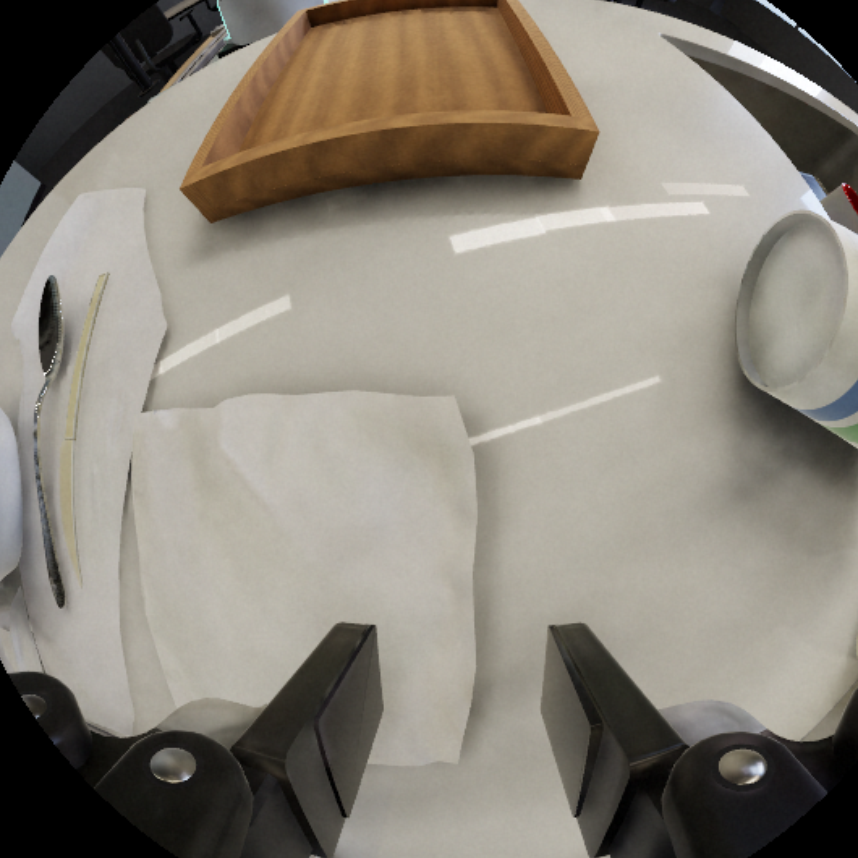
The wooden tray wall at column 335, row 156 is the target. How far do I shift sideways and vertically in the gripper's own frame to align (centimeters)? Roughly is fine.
It's 4 centimeters to the left and 14 centimeters up.
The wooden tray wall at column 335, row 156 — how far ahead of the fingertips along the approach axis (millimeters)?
That'd be 19 millimeters.
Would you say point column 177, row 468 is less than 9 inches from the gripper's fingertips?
Yes.
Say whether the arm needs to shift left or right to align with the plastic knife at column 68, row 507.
Left, judging by the image.
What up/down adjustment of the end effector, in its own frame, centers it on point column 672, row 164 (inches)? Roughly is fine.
In the gripper's own frame, the vertical correction needed to align with point column 672, row 164 is 7 inches up.
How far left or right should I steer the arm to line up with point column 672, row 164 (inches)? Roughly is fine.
From here, 4 inches to the right.
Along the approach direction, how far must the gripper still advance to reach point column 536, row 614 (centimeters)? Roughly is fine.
Approximately 4 centimeters.
